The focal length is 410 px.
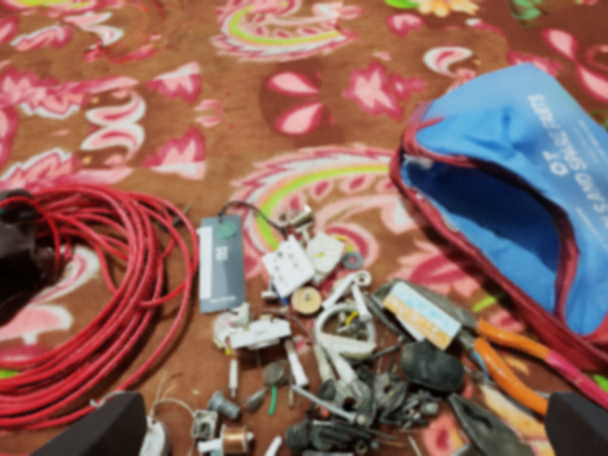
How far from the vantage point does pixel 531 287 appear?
0.38 m

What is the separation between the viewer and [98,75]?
0.58 metres

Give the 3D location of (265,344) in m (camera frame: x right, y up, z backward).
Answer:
(-0.032, -0.099, -0.349)

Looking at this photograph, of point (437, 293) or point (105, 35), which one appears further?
point (105, 35)

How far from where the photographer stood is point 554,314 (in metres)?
0.36

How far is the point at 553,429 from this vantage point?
0.08m

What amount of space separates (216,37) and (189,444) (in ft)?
1.80

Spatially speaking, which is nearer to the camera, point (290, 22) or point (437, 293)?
point (437, 293)

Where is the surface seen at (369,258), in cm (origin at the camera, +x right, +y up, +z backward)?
(6.7, -3.2, -41.6)

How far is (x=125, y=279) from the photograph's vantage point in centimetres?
37.6

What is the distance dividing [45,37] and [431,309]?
68.1 cm

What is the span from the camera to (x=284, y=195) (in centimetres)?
46.2

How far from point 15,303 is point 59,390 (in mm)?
115

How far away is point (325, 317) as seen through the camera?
37.5cm

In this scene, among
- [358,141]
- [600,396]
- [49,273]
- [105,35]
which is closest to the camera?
[600,396]

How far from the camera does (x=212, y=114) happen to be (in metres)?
0.54

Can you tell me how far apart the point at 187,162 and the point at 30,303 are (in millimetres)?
214
